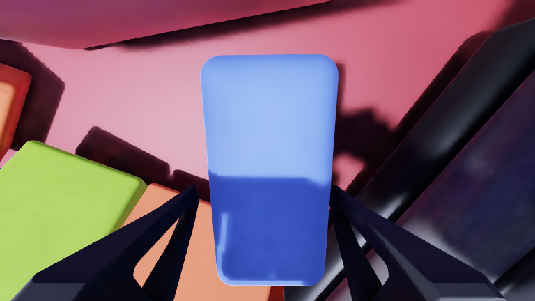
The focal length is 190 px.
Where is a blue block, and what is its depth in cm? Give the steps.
Pixel: (279, 246)
Endpoints: (269, 54), (269, 285)
Size in the image = 285 - 54 = 231 px
Actual size ~ 13.9 cm
Depth = focal length * actual size / size in the image = 190 * 13.9 / 231 = 11.4 cm
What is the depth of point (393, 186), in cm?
24.1
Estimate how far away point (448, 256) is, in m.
0.06
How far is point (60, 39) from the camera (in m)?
0.24
